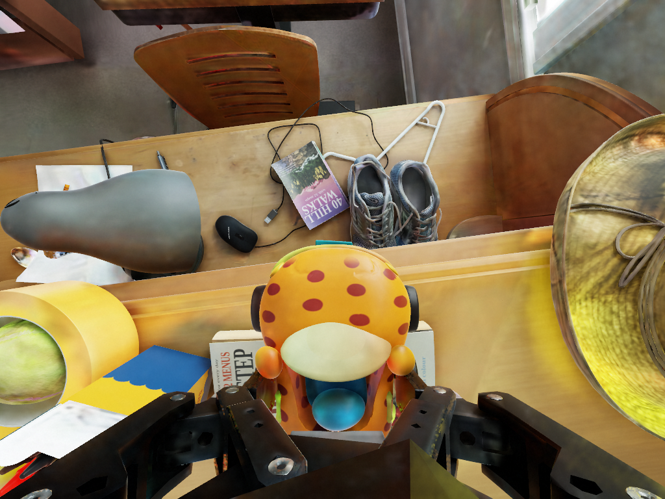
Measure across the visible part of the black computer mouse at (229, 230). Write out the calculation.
Physical size ≈ 10.1 cm
Edges: (216, 221), (254, 246)
Size in the image = √((254 − 216)² + (246 − 221)²) = 45 px
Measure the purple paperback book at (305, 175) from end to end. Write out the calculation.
Physical size ≈ 16.8 cm
Edges: (292, 152), (330, 218)
Size in the image = √((330 − 292)² + (218 − 152)²) = 76 px
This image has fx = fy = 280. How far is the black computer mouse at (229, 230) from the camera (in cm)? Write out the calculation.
Distance from the camera = focal length × physical size ÷ size in the image = 280 × 10.1 ÷ 45 = 62.8 cm
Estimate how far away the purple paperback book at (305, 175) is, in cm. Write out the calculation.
Distance from the camera = focal length × physical size ÷ size in the image = 280 × 16.8 ÷ 76 = 61.9 cm
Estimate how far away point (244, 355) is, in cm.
22.0
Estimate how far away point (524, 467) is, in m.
0.093
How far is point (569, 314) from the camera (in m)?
0.212
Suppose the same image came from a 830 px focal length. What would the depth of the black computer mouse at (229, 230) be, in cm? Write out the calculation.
Distance from the camera = focal length × physical size ÷ size in the image = 830 × 10.1 ÷ 45 = 186.3 cm
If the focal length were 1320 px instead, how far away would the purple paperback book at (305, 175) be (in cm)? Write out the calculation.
Distance from the camera = focal length × physical size ÷ size in the image = 1320 × 16.8 ÷ 76 = 291.8 cm
